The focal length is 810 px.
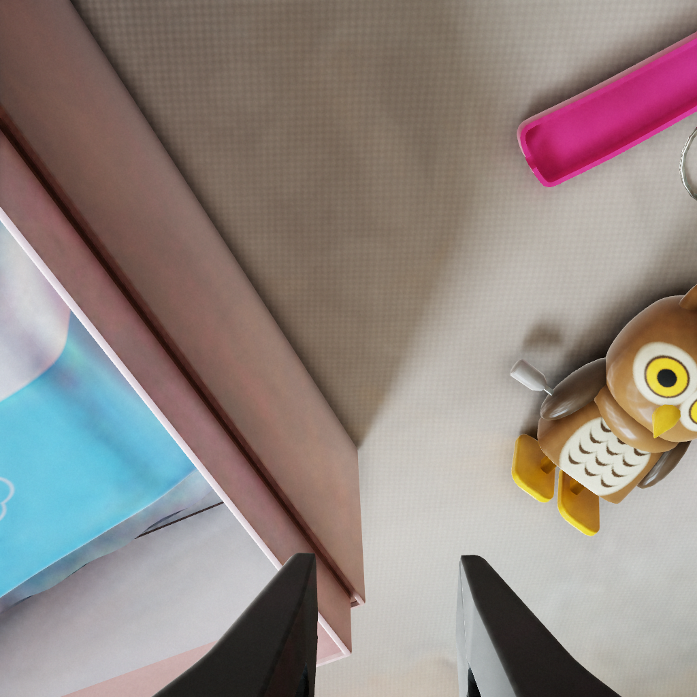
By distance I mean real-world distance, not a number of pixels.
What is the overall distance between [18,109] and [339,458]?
118mm

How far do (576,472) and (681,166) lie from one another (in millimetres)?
79

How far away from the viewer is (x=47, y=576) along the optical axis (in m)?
0.211

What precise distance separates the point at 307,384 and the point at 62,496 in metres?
0.065

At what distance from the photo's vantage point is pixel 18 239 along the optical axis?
119 mm

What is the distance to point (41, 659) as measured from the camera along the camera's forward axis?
8.55 inches

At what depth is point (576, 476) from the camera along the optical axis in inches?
8.18

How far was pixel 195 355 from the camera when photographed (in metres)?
0.152

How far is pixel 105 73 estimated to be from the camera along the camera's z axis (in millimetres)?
167

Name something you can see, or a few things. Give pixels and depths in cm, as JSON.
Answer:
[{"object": "pink box", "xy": [305, 444], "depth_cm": 19.0}, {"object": "pink toy strainer", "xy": [638, 92], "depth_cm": 17.5}]

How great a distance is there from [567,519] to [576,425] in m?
0.026

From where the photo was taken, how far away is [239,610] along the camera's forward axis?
0.196 m

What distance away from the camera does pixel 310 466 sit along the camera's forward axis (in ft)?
0.613

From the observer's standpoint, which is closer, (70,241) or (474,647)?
(474,647)

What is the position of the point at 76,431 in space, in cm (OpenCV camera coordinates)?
(-5.8, 1.8, 17.3)

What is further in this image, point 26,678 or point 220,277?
point 26,678

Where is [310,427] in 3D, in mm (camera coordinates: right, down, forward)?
(-9, 19, 199)

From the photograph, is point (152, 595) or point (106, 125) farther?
point (152, 595)
